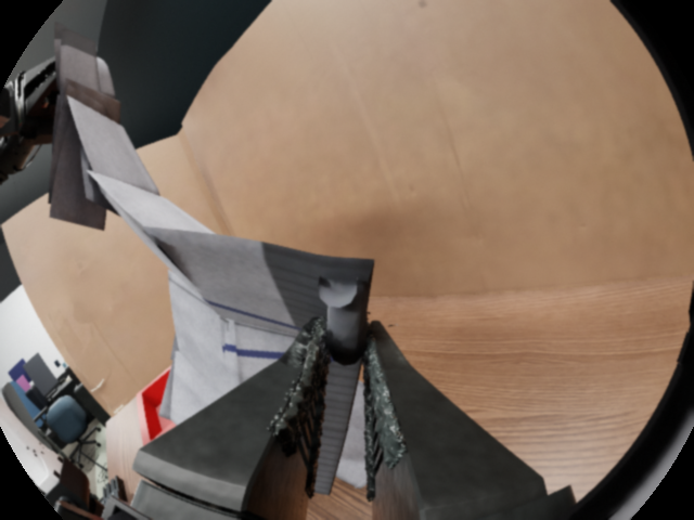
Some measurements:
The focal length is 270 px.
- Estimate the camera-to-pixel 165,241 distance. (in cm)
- roughly 8.1 centimeters
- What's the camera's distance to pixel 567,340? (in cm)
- roughly 27.0 centimeters
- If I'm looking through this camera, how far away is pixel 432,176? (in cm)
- roughly 41.0 centimeters
